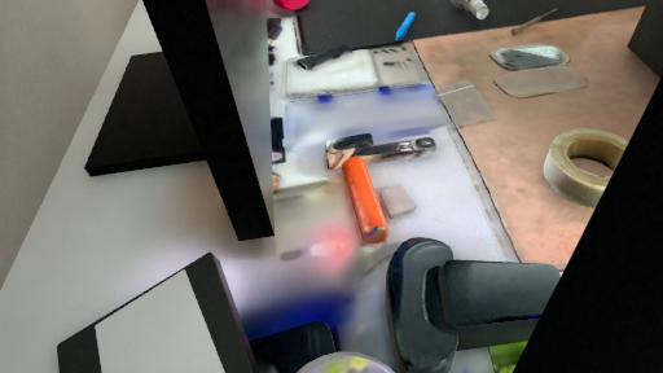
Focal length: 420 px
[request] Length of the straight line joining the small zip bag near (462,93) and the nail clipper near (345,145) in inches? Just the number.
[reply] 4.9
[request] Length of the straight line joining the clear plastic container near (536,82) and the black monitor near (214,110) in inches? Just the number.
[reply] 11.8
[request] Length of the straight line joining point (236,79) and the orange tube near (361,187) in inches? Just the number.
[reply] 4.7
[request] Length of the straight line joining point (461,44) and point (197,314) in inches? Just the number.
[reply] 14.1
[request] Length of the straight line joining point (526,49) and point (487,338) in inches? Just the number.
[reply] 12.0
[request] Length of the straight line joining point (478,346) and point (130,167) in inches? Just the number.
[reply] 11.1
